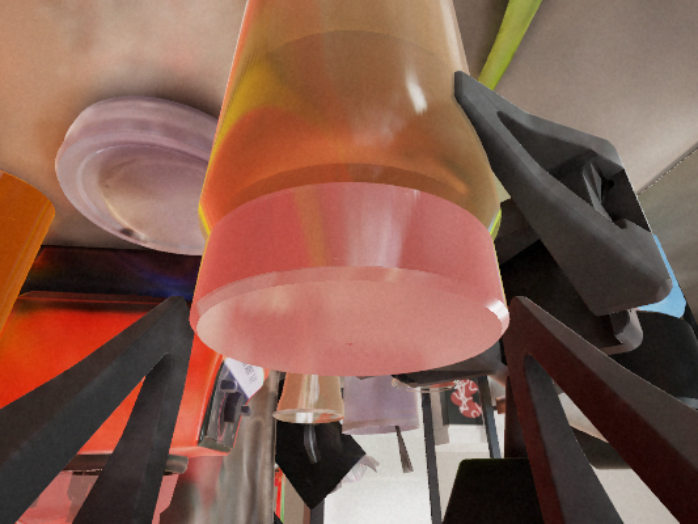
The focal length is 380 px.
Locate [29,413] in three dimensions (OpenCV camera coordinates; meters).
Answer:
(-0.051, 0.024, 0.061)

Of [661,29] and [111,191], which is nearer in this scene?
[661,29]

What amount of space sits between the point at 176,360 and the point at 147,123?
0.151 metres

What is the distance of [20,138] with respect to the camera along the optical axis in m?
0.235

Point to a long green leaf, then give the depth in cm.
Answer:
[520,21], 16.8 cm

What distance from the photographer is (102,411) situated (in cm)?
7.1

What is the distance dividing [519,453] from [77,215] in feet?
1.116

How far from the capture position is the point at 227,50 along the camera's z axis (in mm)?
186

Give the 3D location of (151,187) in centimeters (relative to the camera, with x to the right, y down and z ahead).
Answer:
(-12.3, -4.6, 23.9)

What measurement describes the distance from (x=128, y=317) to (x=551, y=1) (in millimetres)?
345

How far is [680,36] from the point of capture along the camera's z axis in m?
0.179

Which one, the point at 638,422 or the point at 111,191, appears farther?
the point at 111,191

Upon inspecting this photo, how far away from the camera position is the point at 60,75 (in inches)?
7.79

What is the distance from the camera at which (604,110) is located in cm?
21.6

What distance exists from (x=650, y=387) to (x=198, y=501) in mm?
499

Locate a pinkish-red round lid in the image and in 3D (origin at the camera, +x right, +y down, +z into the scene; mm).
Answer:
(441, 296), at (18, 7, 75)

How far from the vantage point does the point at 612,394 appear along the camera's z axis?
0.218 feet

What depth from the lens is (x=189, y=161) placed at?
22.0 cm

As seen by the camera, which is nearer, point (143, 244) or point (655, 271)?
point (655, 271)
